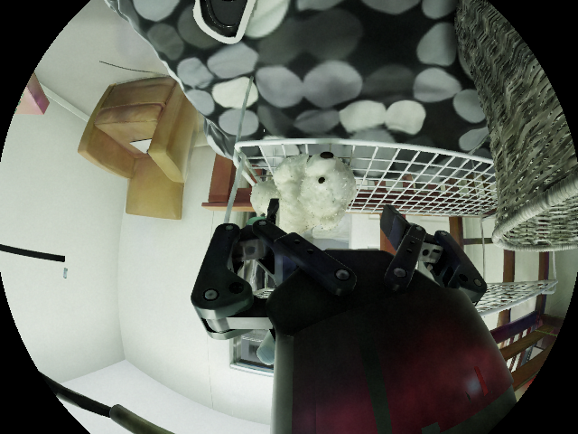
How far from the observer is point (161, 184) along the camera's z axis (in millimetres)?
1394

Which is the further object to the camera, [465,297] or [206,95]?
[206,95]

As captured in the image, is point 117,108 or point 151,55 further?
point 117,108

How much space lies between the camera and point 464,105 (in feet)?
0.768

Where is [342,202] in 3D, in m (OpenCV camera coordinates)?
(0.054, -0.014, 0.198)

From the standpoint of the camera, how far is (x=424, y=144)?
0.371 metres

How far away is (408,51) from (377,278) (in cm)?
30.4

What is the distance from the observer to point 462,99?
22.4 cm

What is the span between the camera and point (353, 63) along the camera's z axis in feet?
0.719

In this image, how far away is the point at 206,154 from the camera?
5.362ft

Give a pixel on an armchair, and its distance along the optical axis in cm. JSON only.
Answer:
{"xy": [171, 129], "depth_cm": 91.1}

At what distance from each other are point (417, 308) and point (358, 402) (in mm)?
24

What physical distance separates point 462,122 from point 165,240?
6.520 ft

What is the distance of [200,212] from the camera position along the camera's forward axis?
60.27 inches

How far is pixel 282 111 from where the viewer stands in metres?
0.347

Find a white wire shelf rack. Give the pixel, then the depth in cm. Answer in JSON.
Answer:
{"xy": [240, 144], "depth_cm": 22.5}

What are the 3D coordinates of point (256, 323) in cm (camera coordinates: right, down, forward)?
(-1.3, 4.1, 7.1)

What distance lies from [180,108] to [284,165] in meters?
1.144

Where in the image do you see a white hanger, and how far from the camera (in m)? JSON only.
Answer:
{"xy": [200, 21], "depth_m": 0.148}

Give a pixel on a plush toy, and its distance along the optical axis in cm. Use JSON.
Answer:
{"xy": [325, 205], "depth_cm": 19.9}
